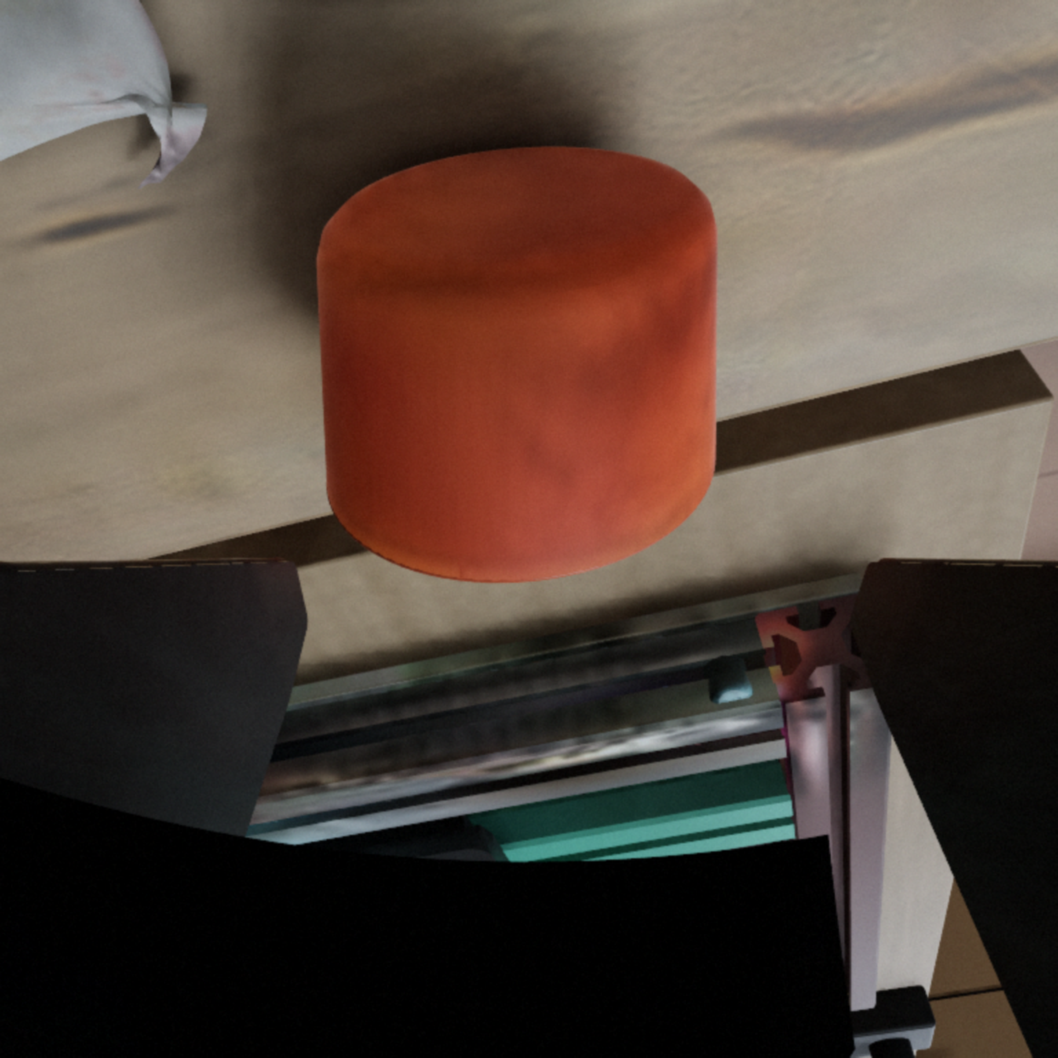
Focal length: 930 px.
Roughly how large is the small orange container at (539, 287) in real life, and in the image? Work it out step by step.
Real size ≈ 7.5 cm
Edge pixels: (517, 147), (517, 582)
Size in pixels = 582 - 147 = 435 px
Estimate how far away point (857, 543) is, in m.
0.34
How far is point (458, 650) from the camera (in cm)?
37.0
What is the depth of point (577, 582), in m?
0.34
